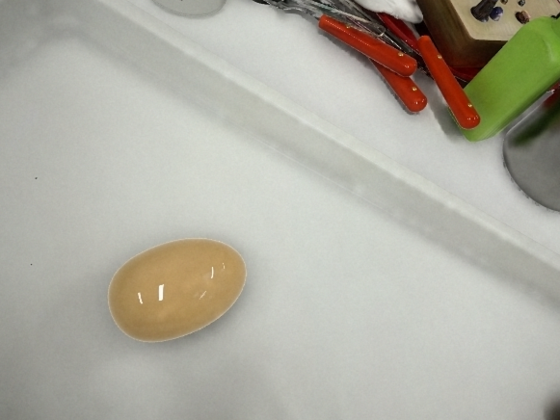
(1) the depth at the green bottle seen at (527, 82)?
[1] 9.9 inches
[2] 5.8 inches
Solution: 1
(2) Is the separation between the red handled utensil seen at (335, 27) and the camera under 20 inches?
[1] Yes
[2] No
Solution: 1
(3) Which one is closer to the lens, the spot at (462, 148) or the egg seen at (167, 306), in this image?
[1] the spot at (462, 148)
[2] the egg seen at (167, 306)
Solution: 2
(4) Which one is less deep in the scene, the spot at (84, 57) or the spot at (420, 29)?
[1] the spot at (84, 57)
[2] the spot at (420, 29)
Solution: 1
(5) what depth is the steel pot seen at (540, 147) at
[1] 10.7 inches
[2] 18.5 inches
Solution: 1
(6) The spot at (246, 107) or the spot at (426, 356), farther from camera?
[1] the spot at (426, 356)
[2] the spot at (246, 107)
Solution: 2
(7) ok so the spot at (511, 103) and the spot at (380, 355), which one is further away from the camera in this shot
[1] the spot at (380, 355)
[2] the spot at (511, 103)
Solution: 2
(8) Measure how far the spot at (462, 148) and the spot at (426, 356) are from each other.
[1] 12.3 inches
[2] 7.0 inches
[3] 4.0 inches
Solution: 2
